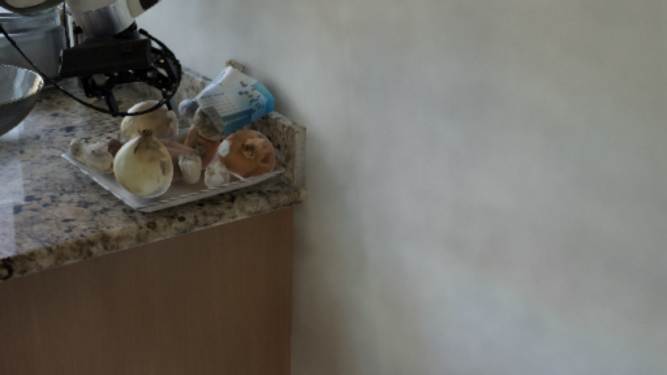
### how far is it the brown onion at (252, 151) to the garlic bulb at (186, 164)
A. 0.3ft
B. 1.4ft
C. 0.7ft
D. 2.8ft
A

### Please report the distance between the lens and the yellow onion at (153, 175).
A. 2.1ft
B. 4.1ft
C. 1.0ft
B

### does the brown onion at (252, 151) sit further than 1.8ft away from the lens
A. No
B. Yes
B

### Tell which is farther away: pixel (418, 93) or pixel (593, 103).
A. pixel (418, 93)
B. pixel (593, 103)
A

